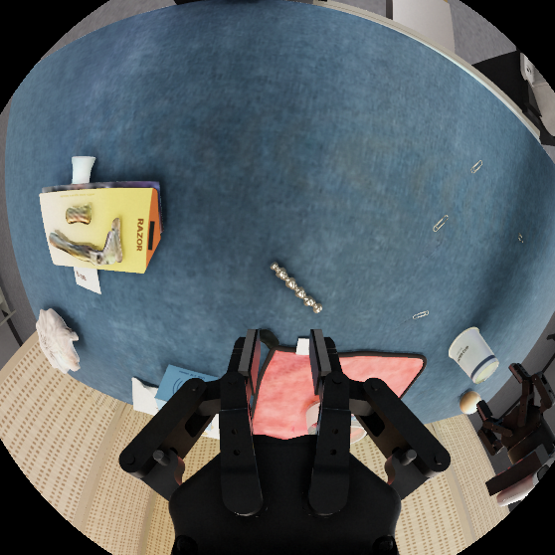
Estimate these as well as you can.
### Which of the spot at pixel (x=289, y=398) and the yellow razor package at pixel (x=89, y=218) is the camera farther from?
the spot at pixel (x=289, y=398)

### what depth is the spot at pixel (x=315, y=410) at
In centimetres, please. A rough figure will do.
34 centimetres

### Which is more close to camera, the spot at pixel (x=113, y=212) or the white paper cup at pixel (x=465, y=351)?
the spot at pixel (x=113, y=212)

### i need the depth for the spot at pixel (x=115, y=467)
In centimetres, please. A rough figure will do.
52 centimetres

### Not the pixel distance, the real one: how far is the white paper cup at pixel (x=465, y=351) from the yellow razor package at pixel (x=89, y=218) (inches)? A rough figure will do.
23 inches

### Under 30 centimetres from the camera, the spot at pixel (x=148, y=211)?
yes

